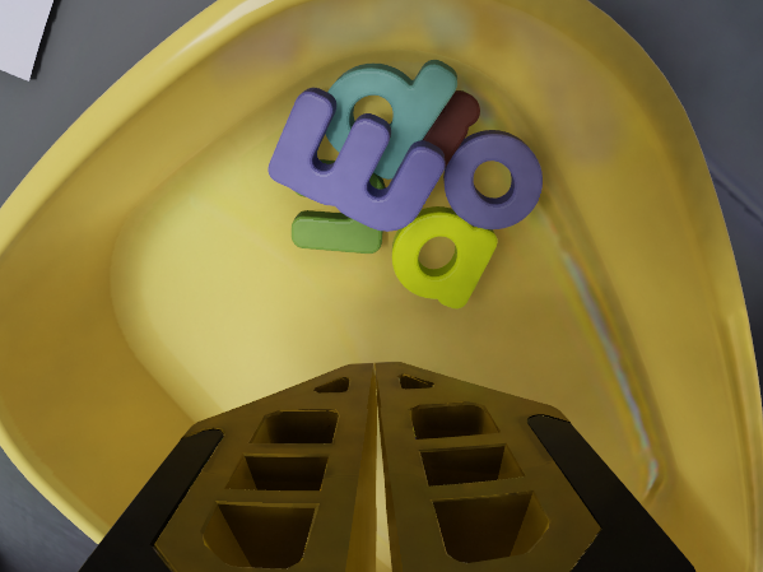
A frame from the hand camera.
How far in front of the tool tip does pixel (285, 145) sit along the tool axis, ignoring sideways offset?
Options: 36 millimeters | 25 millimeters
36 millimeters
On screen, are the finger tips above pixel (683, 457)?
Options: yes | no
yes
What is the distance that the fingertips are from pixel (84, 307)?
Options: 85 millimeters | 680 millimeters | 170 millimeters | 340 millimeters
85 millimeters
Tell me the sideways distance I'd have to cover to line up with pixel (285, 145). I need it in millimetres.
Left 19 millimeters
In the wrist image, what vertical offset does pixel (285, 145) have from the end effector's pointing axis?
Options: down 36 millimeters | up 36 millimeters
up 36 millimeters
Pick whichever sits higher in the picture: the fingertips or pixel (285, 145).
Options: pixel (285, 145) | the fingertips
pixel (285, 145)
